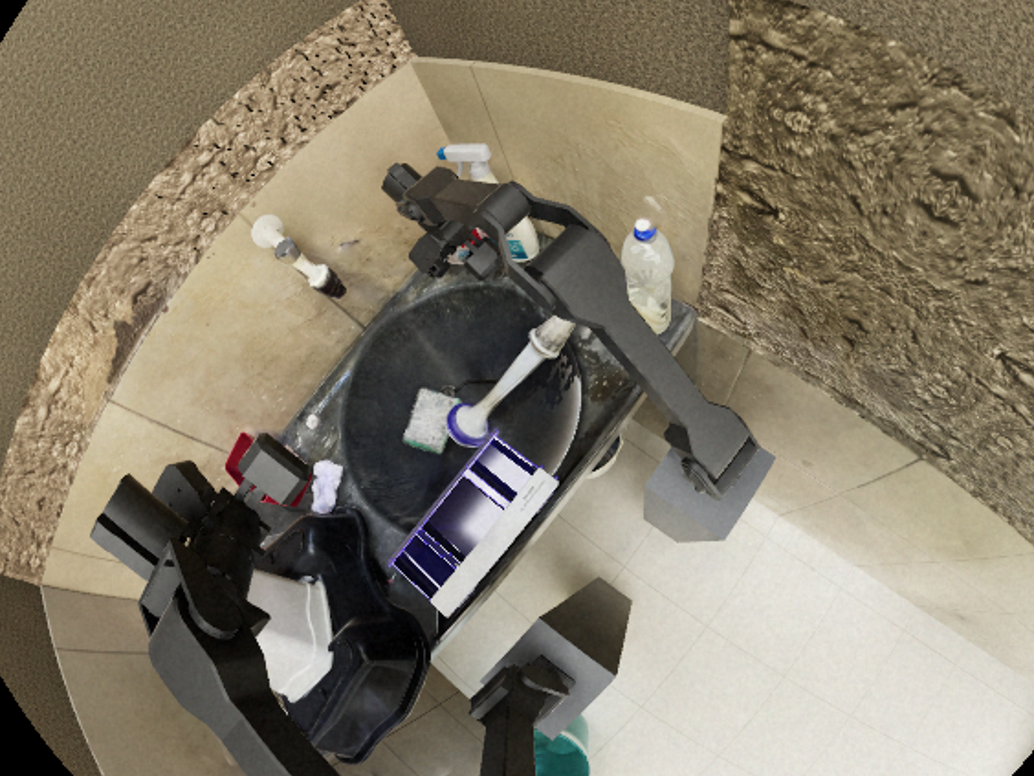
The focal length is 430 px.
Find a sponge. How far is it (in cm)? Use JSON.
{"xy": [435, 408], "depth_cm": 84.7}
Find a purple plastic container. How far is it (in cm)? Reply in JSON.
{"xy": [440, 562], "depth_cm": 58.0}
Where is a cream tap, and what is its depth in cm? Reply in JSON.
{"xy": [330, 281], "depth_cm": 49.8}
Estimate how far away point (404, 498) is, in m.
0.725
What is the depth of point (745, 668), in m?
1.040
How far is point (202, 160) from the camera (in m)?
0.399
